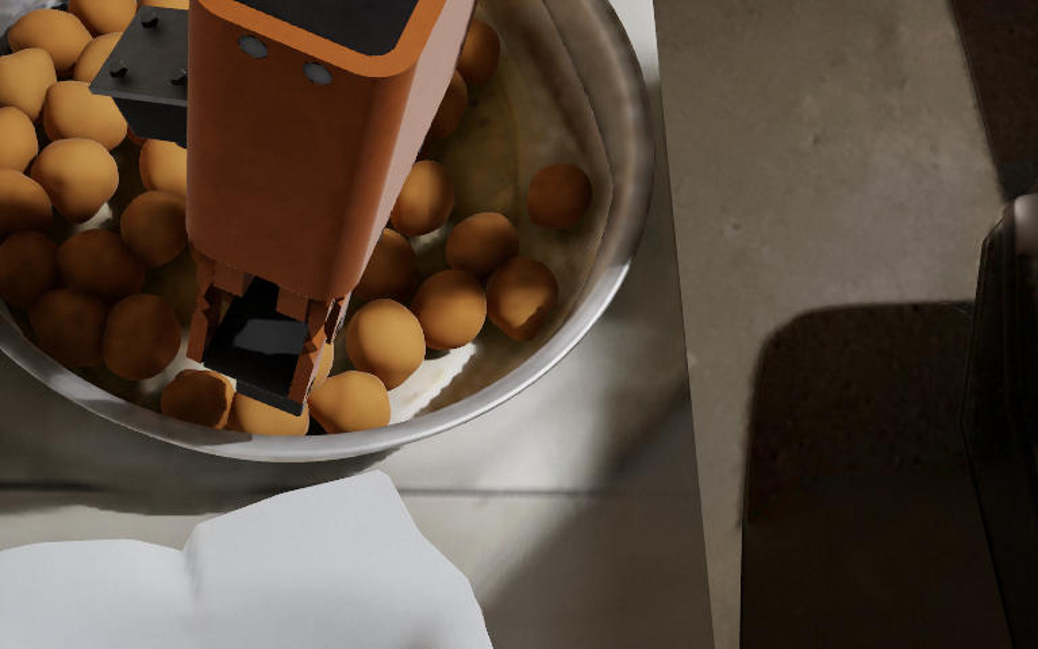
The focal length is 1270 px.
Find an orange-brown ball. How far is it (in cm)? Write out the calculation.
Location: (61, 313)
Edges: (31, 322), (104, 331)
Size in pixels = sqrt((104 - 31)**2 + (331 - 322)**2) = 74 px
Real size ~ 2.7 cm
Distance = focal length * real size / size in pixels = 1270 * 2.7 / 74 = 46.3 cm
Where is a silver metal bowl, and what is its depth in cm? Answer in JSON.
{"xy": [633, 187], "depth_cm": 47.5}
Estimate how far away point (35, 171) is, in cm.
46.4
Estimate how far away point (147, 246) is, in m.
0.46
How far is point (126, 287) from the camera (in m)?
0.46
